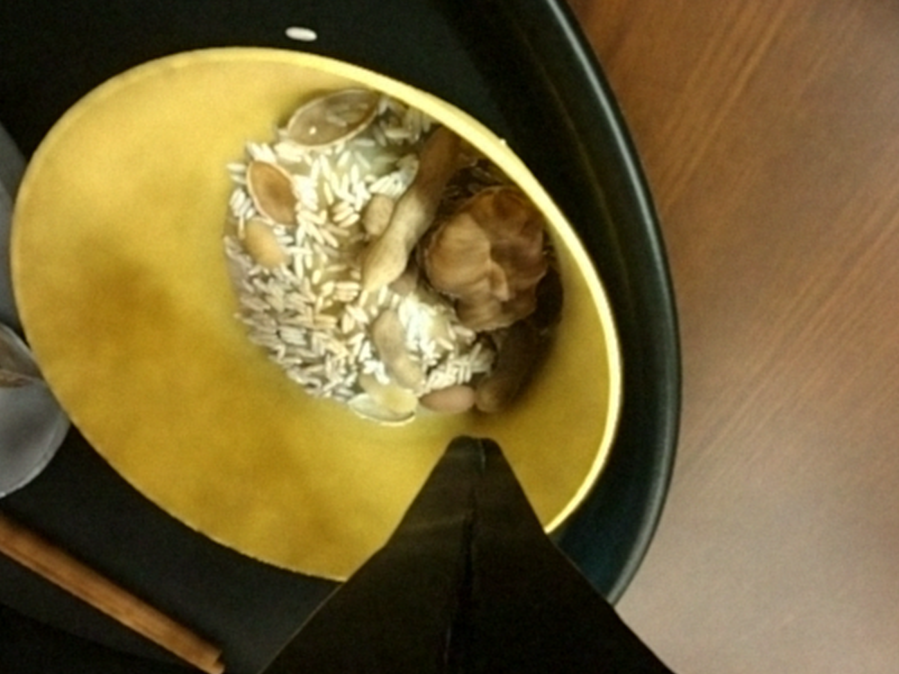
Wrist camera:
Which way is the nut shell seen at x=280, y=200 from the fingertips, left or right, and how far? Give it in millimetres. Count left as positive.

+46

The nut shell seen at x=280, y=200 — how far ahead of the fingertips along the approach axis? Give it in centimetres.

6.8

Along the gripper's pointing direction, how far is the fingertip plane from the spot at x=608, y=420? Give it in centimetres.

1.6

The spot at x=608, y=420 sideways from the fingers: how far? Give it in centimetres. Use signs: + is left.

-2.5

